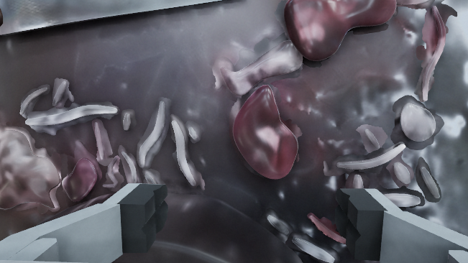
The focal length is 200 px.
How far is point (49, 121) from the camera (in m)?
0.17
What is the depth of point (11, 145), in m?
0.18
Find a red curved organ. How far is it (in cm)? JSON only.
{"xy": [262, 142], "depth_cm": 16.1}
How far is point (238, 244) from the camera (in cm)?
14.2
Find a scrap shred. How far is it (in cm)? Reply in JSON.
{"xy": [438, 14], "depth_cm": 15.6}
